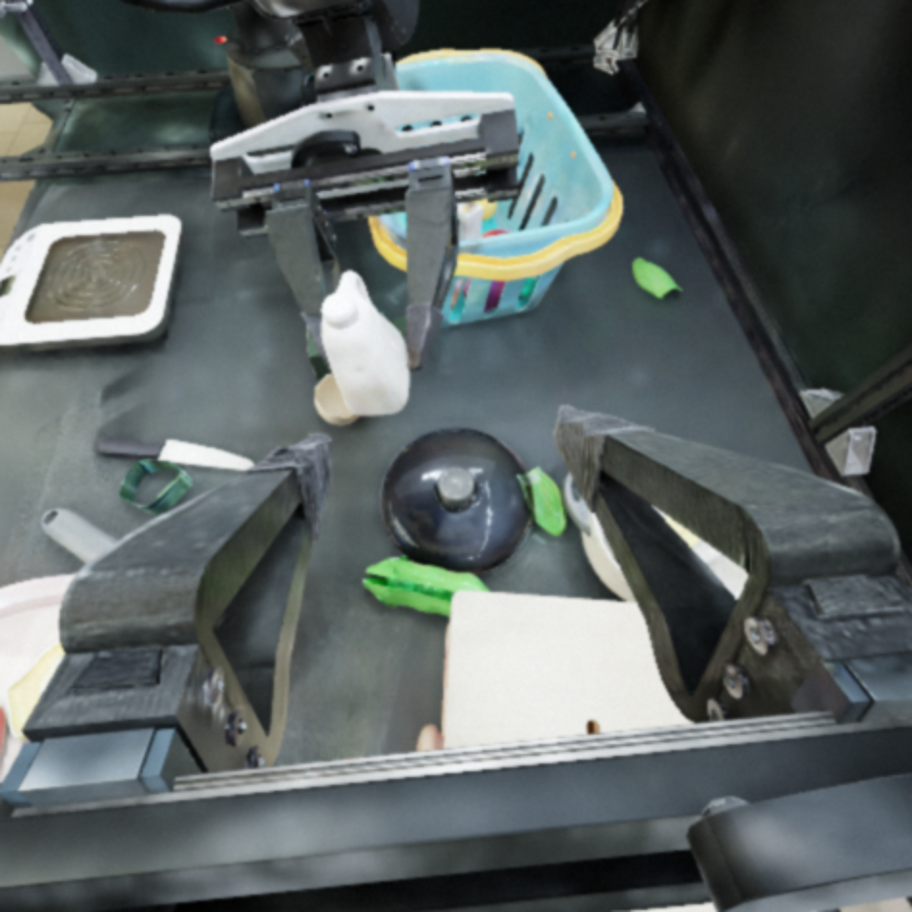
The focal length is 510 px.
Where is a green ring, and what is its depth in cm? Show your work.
Position in the image: (132, 477)
Edge pixels: (133, 464), (173, 504)
Span in pixels = sqrt((173 - 133)^2 + (504 - 464)^2) = 57 px
Actual span ≈ 4.6 cm
Depth = focal length * actual span / span in pixels = 510 * 4.6 / 57 = 41.2 cm
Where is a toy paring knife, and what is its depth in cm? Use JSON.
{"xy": [214, 456], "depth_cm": 41.4}
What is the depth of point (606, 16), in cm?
67.4
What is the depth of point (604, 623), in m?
0.251
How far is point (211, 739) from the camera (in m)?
0.073
